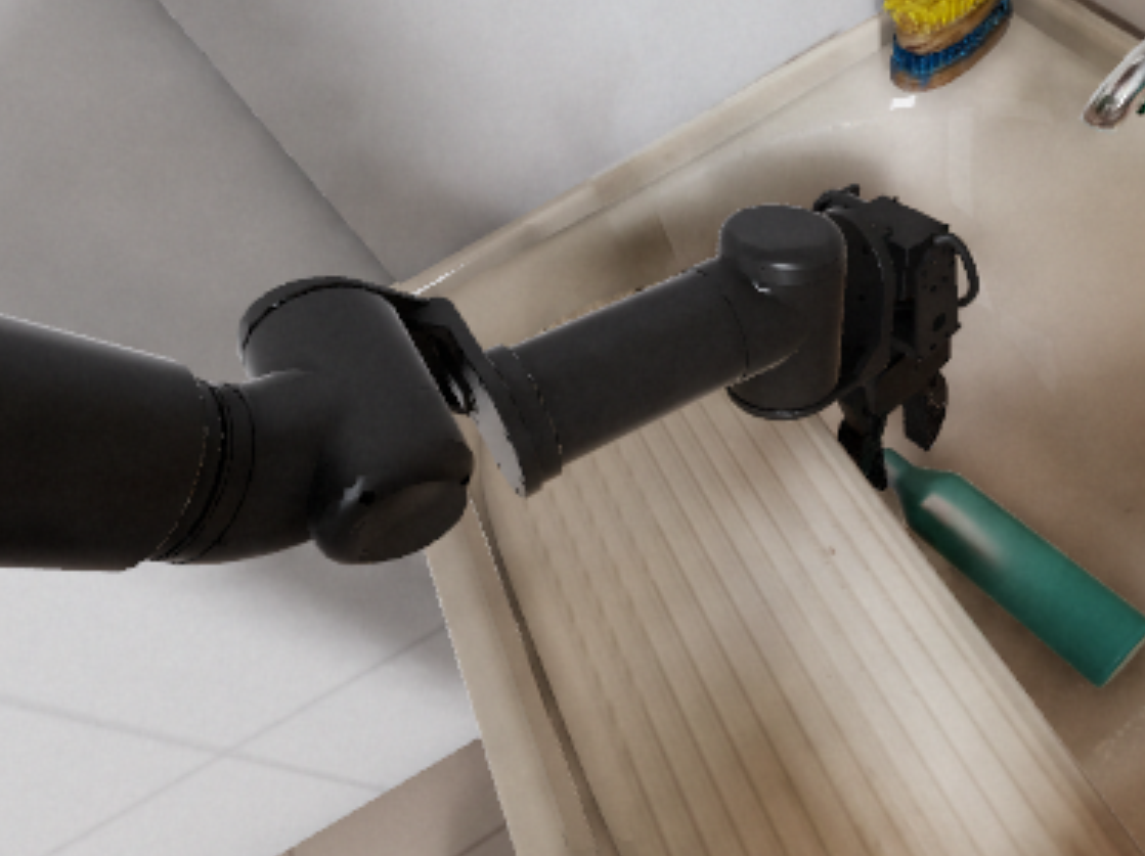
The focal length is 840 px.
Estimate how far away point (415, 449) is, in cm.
35.0
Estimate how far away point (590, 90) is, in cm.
63.3
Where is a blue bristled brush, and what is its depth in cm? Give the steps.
Position in the image: (974, 44)
Edges: (890, 70), (1009, 26)
Size in the image = sqrt((1009 - 890)^2 + (70 - 26)^2) = 127 px
True size: about 10.3 cm
Depth = focal length * true size / size in the image = 840 * 10.3 / 127 = 68.1 cm
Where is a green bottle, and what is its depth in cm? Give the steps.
Position in the image: (1075, 630)
Edges: (980, 588), (1029, 527)
Size in the image = sqrt((1029 - 980)^2 + (588 - 527)^2) = 78 px
True size: about 6.1 cm
Depth = focal length * true size / size in the image = 840 * 6.1 / 78 = 65.7 cm
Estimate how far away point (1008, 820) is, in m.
0.447
